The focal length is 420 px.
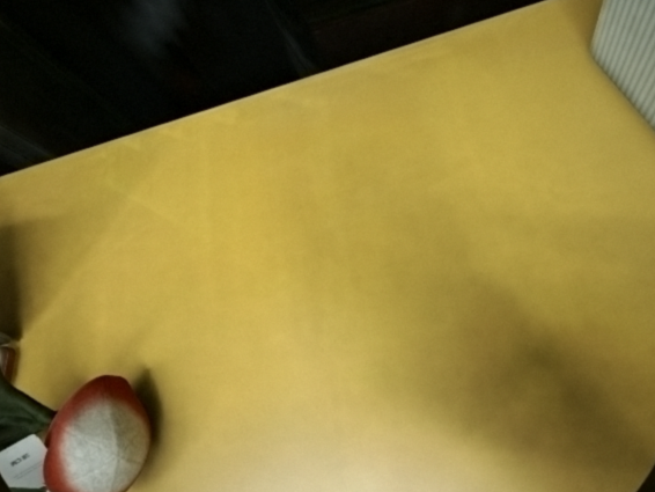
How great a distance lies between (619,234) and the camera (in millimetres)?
302

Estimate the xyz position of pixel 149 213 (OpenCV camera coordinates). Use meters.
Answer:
(-0.187, -0.034, 0.443)

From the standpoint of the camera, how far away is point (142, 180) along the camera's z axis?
462mm

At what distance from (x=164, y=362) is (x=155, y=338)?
0.026 m

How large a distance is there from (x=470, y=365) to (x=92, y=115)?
67.9 cm

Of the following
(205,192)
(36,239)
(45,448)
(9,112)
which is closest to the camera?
(45,448)

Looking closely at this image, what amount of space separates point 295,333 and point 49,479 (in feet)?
0.660

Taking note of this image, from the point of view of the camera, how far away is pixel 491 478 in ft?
0.899

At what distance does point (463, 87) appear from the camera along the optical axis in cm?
38.2

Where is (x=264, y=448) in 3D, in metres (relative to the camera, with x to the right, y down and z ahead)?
(-0.049, 0.159, 0.325)

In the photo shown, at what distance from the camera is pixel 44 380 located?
0.410m

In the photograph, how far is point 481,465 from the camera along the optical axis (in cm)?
27.8

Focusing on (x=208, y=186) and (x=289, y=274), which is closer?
(x=289, y=274)

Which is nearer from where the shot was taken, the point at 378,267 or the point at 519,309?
the point at 519,309

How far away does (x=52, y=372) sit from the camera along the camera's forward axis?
0.410m

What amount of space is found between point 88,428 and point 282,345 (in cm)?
15.1

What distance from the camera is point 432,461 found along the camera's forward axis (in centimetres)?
28.8
